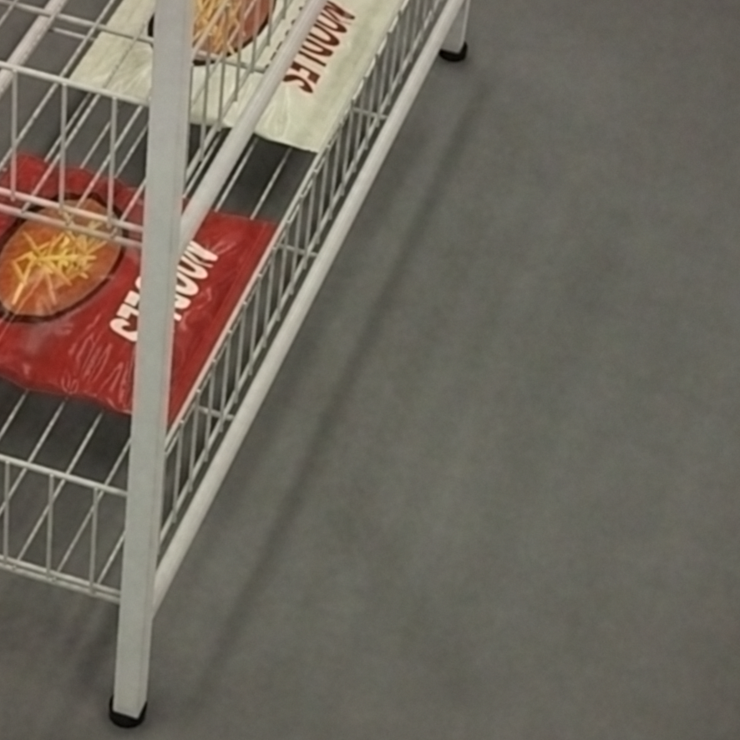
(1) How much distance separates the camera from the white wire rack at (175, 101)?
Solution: 130 cm
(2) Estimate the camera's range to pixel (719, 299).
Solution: 191 cm
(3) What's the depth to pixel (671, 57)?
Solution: 212 cm
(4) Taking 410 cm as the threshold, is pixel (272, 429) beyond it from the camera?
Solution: No
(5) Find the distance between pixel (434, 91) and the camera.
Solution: 206 cm
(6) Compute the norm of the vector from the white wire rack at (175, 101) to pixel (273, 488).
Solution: 49 cm
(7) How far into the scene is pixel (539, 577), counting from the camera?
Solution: 171 cm
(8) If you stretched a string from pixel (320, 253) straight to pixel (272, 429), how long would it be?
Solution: 12 cm
